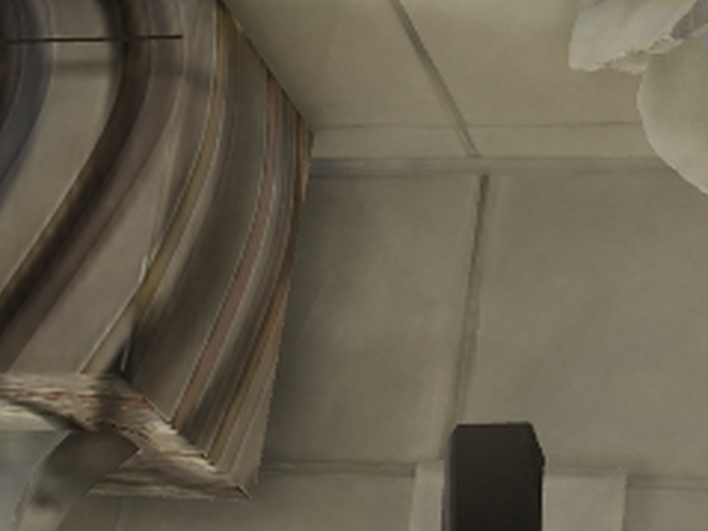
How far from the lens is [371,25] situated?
0.576 m

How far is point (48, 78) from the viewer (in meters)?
0.564

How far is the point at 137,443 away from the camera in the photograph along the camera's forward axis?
1.846ft

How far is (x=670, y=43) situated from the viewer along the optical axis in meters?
0.484

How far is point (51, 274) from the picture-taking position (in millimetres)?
535

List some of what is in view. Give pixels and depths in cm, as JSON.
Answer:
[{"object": "striped tissue box", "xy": [125, 292], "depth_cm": 52.5}]

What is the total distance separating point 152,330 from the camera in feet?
1.745

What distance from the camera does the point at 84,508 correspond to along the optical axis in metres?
0.647

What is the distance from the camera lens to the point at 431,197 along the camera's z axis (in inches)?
25.78
